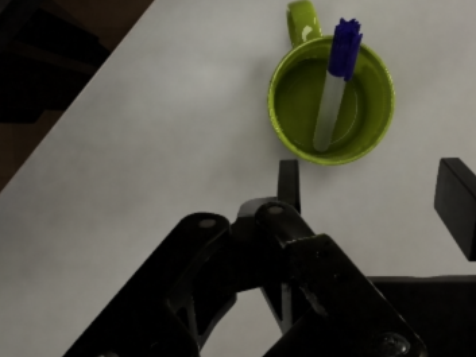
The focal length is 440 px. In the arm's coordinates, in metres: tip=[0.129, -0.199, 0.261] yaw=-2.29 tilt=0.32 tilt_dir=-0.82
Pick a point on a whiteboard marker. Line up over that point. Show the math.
Whiteboard marker: at (333, 94)
Going straight down, the gripper lands at: (317, 151)
Gap right in the image ~ 0.006 m
Gap up in the image ~ 0.043 m
Image right, in the arm's axes = (cos(yaw), sin(yaw)) = (cos(-2.29), sin(-2.29)) = (-0.659, -0.752)
Image up, in the arm's axes = (-sin(yaw), cos(yaw)) = (0.752, -0.659)
Move = gap right * image right + gap up * image up = 0.006 * (-0.659, -0.752) + 0.043 * (0.752, -0.659) = (0.028, -0.033) m
New position = tip + move = (0.129, -0.199) + (0.028, -0.033) = (0.157, -0.232) m
Distance to move = sqrt(0.028**2 + (-0.033)**2) = 0.043 m
Lined up already (within 0.02 m)? 0.043 >= 0.02, so no
